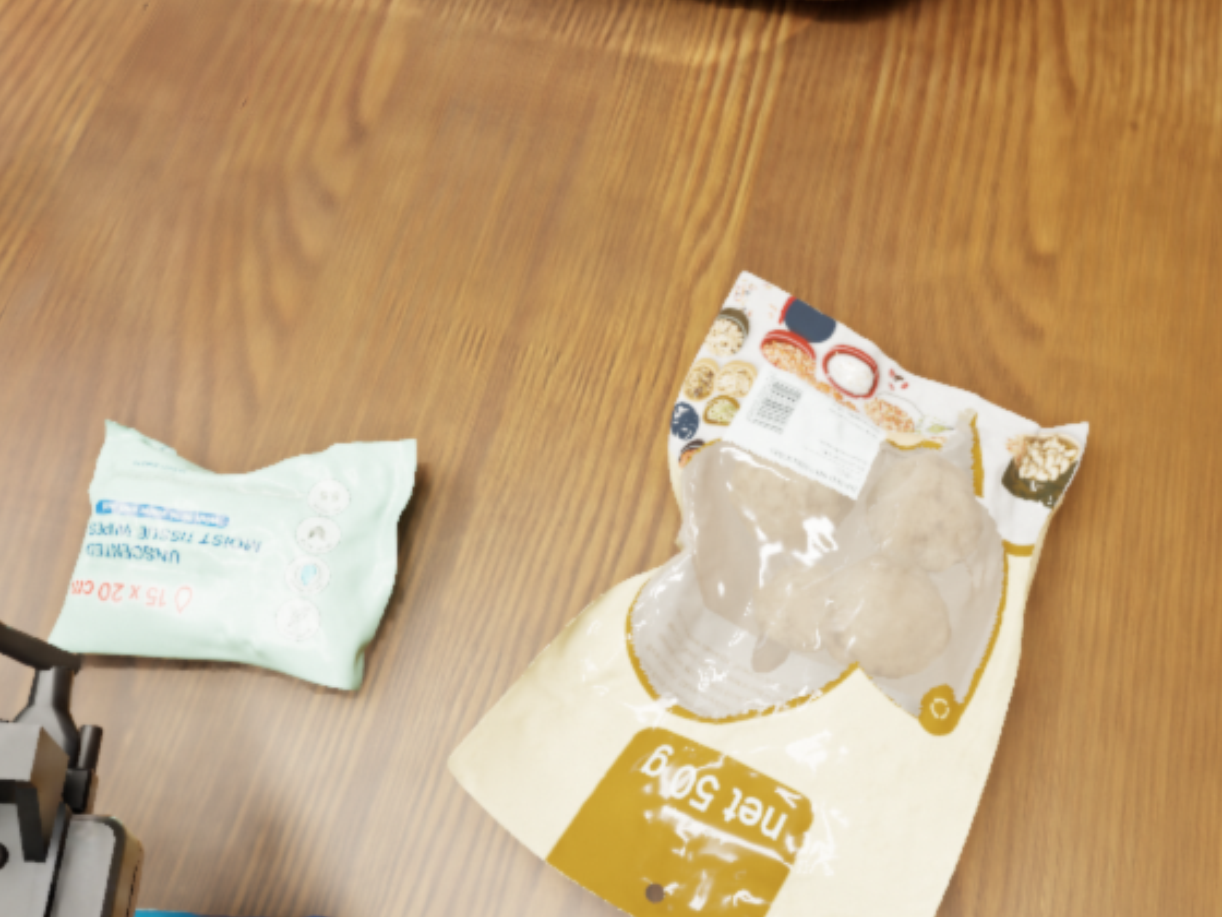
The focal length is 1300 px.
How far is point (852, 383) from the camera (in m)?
0.451
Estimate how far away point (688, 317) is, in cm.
49.7
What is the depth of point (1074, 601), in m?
0.443
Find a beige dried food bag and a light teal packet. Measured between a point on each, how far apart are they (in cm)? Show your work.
Beige dried food bag: pixel (821, 800), depth: about 39.3 cm
Light teal packet: pixel (254, 566), depth: about 43.1 cm
Gap in the image plane: about 19.7 cm
Depth gap = 43.1 - 39.3 = 3.8 cm
Distance = sqrt(gap in the image plane^2 + depth gap^2) = sqrt(19.7^2 + 3.8^2) = 20.1 cm
